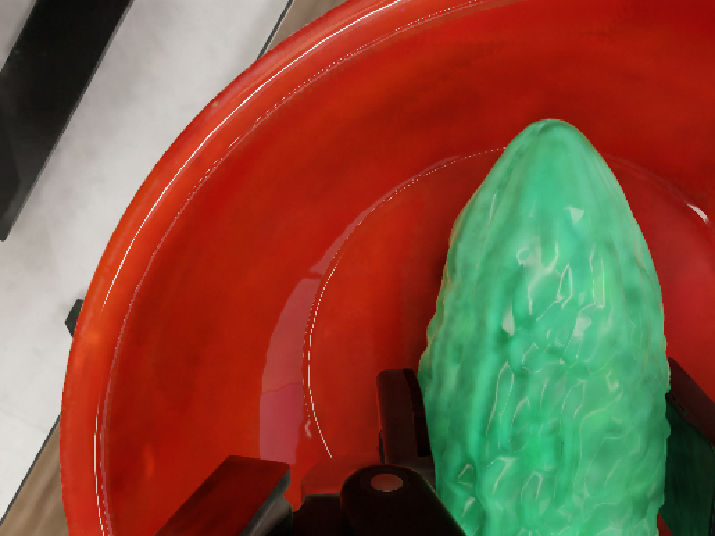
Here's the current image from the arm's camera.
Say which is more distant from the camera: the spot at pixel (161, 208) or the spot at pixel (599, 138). spot at pixel (599, 138)
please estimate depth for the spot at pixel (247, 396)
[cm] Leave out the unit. 17.9
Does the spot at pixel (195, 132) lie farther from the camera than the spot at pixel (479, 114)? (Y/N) N
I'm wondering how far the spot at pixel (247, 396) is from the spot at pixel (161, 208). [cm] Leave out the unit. 6.1
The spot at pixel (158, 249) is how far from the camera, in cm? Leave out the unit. 13.1
